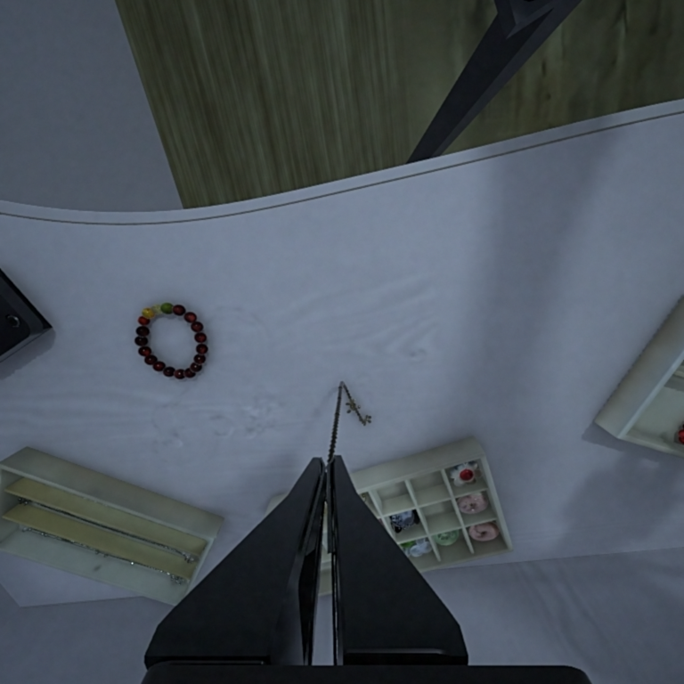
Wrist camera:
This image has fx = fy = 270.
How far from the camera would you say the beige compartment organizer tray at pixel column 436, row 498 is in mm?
275 millimetres
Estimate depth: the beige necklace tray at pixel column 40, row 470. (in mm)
279 millimetres
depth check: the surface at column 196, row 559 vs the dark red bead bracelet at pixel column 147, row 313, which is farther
the surface at column 196, row 559
